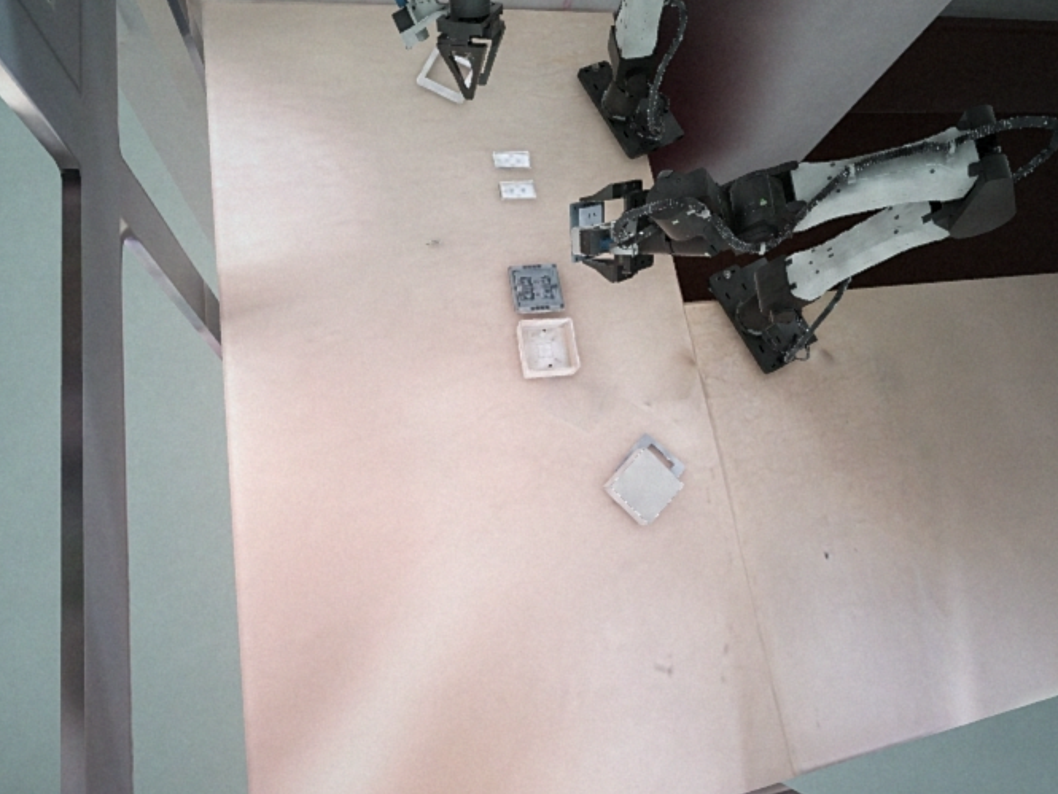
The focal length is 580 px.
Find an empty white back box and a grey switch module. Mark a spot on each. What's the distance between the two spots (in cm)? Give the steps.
Empty white back box: at (556, 346), depth ~ 94.7 cm
Grey switch module: at (536, 287), depth ~ 95.3 cm
Gap across the image ~ 10.2 cm
Depth gap = 95.3 - 94.7 = 0.6 cm
Total distance = sqrt(gap across the image**2 + depth gap**2) = sqrt(10.2**2 + 0.6**2) = 10.2 cm
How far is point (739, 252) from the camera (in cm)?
71.9
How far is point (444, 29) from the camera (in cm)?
77.4
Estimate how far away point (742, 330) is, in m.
1.005
